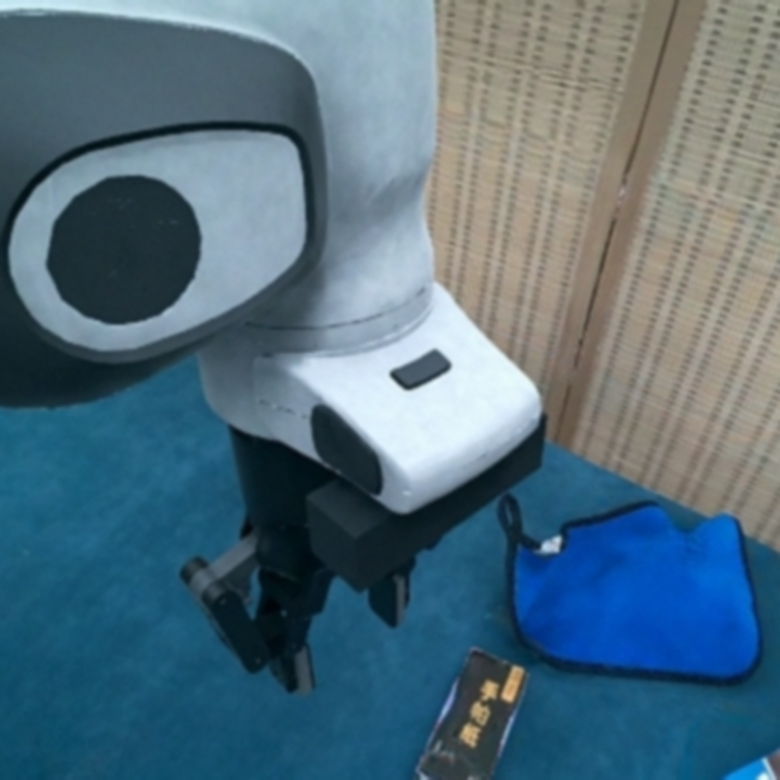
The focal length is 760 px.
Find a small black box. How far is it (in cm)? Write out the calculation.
Pixel: (490, 709)
Edge pixels: (442, 711), (504, 740)
Span in pixels = sqrt((504 - 442)^2 + (740 - 711)^2) = 68 px
Physical span ≈ 4.9 cm
Distance from the camera = focal length * physical span / span in pixels = 760 * 4.9 / 68 = 54.8 cm
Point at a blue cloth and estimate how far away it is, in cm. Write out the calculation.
Pixel: (664, 575)
Edge pixels: (507, 583), (755, 598)
Span in pixels = sqrt((755 - 507)^2 + (598 - 583)^2) = 248 px
Physical span ≈ 22.3 cm
Distance from the camera = focal length * physical span / span in pixels = 760 * 22.3 / 248 = 68.3 cm
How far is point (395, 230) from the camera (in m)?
0.238
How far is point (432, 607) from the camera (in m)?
0.670
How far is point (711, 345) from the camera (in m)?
1.040
